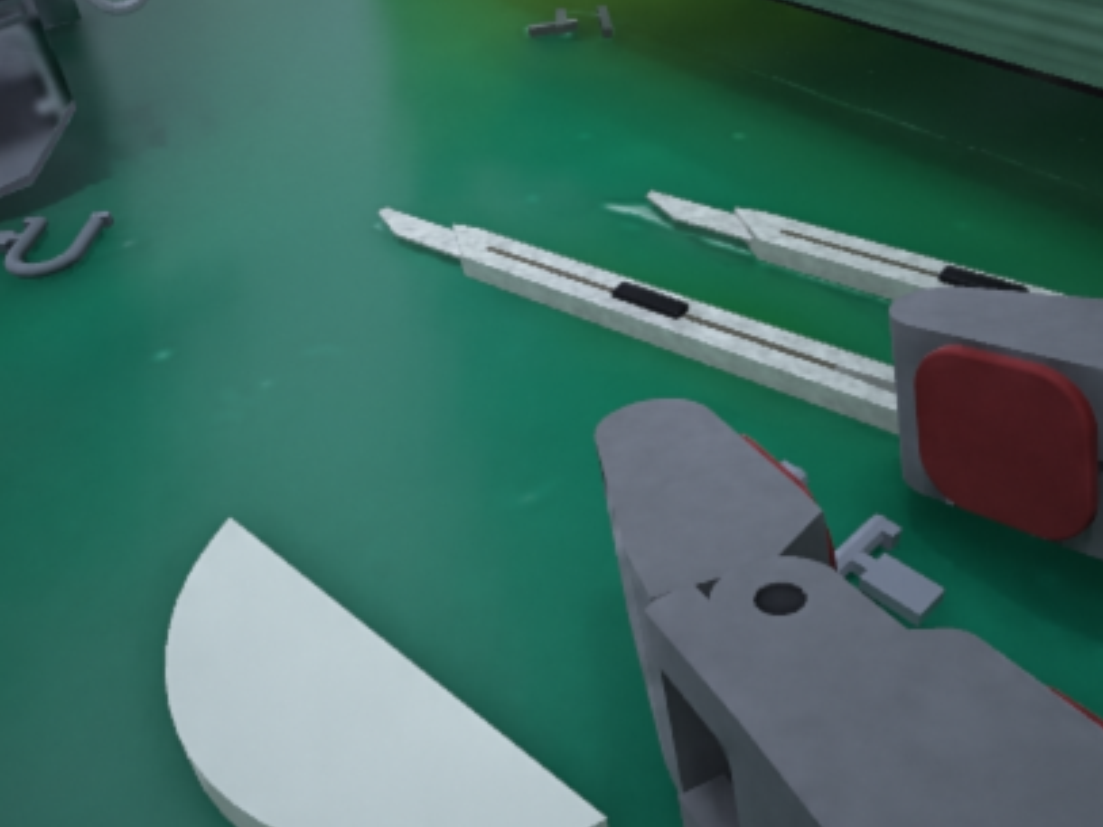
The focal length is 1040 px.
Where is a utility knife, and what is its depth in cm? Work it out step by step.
Position in the image: (624, 307)
Edge pixels: (634, 336), (651, 287)
Size in the image = √((651 - 634)² + (336 - 287)²) = 52 px
Actual size ≈ 1.3 cm
Distance from the camera = focal length × actual size / size in the image = 1040 × 1.3 / 52 = 26.0 cm
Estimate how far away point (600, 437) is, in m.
0.165
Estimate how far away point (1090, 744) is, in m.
0.092
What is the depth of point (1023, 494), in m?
0.171
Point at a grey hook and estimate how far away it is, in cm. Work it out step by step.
Position in the image: (920, 603)
Edge pixels: (853, 534), (932, 612)
Size in the image = √((932 - 853)² + (612 - 534)²) = 111 px
Actual size ≈ 1.9 cm
Distance from the camera = focal length × actual size / size in the image = 1040 × 1.9 / 111 = 17.8 cm
